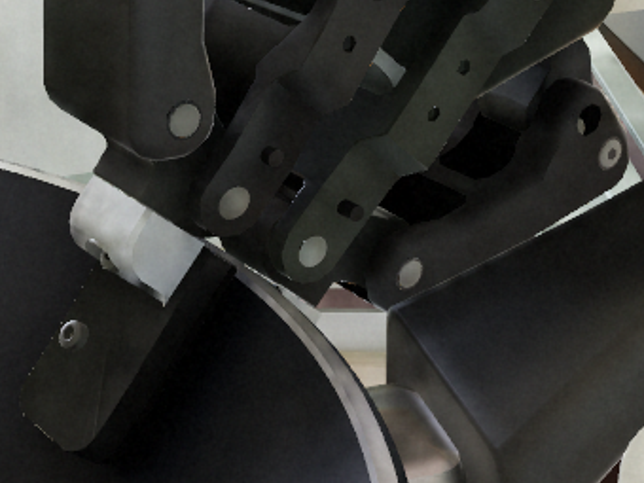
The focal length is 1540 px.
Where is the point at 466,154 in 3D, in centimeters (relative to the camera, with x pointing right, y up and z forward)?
(2.7, 1.6, 28.3)

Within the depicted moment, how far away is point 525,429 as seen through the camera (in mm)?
199

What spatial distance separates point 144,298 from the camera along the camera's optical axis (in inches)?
9.29

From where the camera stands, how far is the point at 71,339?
0.763 ft

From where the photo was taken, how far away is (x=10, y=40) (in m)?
0.488

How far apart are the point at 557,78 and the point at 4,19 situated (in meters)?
0.260

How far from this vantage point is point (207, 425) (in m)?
0.229

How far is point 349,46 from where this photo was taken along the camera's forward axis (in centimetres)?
22.9

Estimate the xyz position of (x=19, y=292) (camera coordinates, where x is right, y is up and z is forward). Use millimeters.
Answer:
(-52, -9, 268)

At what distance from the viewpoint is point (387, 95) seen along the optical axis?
0.795 ft

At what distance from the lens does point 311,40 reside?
224 millimetres

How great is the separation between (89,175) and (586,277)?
36.5cm

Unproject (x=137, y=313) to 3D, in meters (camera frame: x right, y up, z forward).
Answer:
(-0.028, -0.011, 0.236)

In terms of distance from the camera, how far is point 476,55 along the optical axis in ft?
0.802
